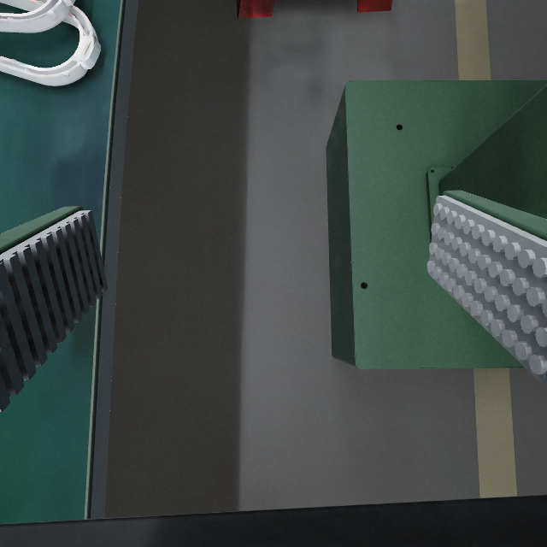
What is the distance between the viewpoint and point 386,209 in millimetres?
736

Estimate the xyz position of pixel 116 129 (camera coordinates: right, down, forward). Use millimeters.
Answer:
(-122, -112, 314)

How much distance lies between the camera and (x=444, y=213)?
0.10 meters

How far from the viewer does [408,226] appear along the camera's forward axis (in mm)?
732

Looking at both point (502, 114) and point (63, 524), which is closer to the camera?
point (63, 524)

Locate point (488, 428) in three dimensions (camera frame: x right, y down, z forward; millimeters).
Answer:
(530, 383, 996)

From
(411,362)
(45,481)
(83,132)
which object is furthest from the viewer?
(411,362)

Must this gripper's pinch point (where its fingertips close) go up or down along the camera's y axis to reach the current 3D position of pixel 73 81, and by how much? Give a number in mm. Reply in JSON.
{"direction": "up", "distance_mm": 131}

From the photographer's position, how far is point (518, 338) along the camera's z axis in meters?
0.07

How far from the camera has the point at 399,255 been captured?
72.4cm

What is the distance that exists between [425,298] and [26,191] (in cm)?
62.2

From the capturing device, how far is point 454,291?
94 mm

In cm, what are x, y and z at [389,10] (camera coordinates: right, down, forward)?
(33.3, -75.5, 116.0)

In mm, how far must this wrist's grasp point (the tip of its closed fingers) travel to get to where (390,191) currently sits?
671

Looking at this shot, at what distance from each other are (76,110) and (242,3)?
1015 millimetres

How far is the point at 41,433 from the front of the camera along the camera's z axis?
0.891 ft

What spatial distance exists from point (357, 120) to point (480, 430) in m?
0.80

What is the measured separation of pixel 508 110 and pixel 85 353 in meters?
0.84

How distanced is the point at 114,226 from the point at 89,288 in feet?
0.76

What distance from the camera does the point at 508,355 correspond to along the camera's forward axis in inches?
27.59

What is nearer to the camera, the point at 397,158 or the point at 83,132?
the point at 83,132

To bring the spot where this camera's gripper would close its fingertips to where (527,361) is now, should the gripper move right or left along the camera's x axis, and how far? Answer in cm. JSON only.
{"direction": "right", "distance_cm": 4.7}

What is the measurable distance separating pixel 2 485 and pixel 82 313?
253 millimetres

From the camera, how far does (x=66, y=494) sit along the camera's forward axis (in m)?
0.27

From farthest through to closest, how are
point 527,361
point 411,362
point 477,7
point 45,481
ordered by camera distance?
point 477,7 > point 411,362 > point 45,481 > point 527,361

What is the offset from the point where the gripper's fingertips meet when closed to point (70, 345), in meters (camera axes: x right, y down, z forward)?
(-0.138, 0.064, 0.160)
